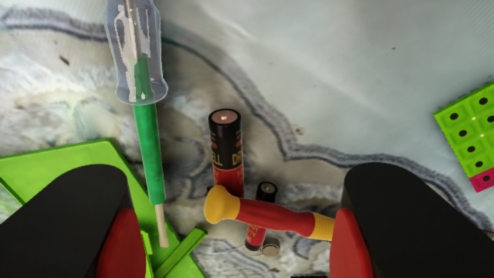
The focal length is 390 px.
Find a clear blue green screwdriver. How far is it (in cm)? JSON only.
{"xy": [132, 52], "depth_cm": 13.3}
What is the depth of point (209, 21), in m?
0.146
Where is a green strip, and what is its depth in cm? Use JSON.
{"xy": [166, 268], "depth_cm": 22.4}
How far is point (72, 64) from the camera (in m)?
0.157
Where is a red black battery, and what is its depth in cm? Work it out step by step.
Position in the image: (227, 175)
Edge pixels: (211, 154), (242, 152)
Size in pixels = sqrt((242 - 211)^2 + (154 - 152)^2) = 31 px
Actual size: about 1.4 cm
Distance = focal length * actual size / size in pixels = 390 * 1.4 / 31 = 17.6 cm
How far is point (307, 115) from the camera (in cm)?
17.0
